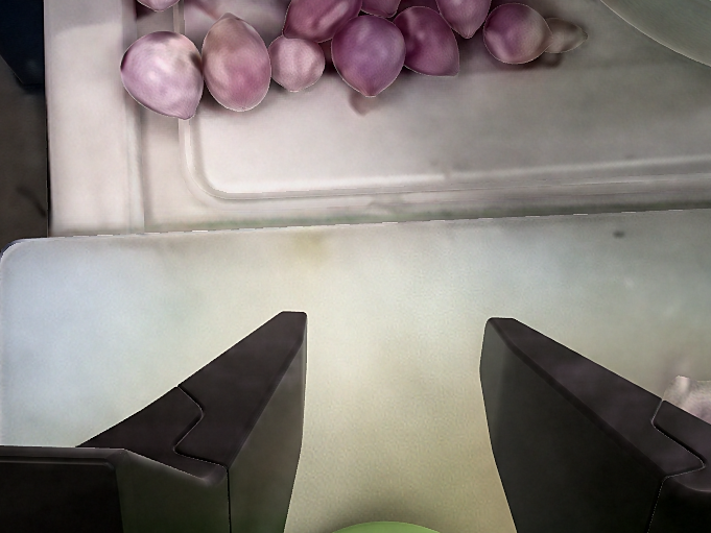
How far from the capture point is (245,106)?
241 mm

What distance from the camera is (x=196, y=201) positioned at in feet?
0.83

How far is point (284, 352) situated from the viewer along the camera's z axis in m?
0.09

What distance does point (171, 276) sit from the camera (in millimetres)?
226

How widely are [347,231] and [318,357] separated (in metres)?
0.04

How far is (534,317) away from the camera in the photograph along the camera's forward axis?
0.24m

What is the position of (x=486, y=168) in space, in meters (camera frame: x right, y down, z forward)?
(0.048, -0.036, 0.261)

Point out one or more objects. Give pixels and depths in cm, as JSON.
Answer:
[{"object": "purple shallot", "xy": [161, 63], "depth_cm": 23.1}]

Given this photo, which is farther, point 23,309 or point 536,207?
point 536,207

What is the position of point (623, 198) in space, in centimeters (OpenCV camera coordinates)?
(10.2, -2.6, 27.2)

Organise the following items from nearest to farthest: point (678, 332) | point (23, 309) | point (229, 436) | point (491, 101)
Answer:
point (229, 436) → point (23, 309) → point (678, 332) → point (491, 101)

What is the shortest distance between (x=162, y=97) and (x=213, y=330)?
0.259 feet

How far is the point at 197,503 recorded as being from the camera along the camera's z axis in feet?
0.17

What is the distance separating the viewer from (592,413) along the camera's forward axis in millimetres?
73

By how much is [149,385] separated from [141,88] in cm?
9.7

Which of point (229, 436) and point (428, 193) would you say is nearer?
point (229, 436)

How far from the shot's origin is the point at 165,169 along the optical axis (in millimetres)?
253

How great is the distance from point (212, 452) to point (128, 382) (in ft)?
0.55
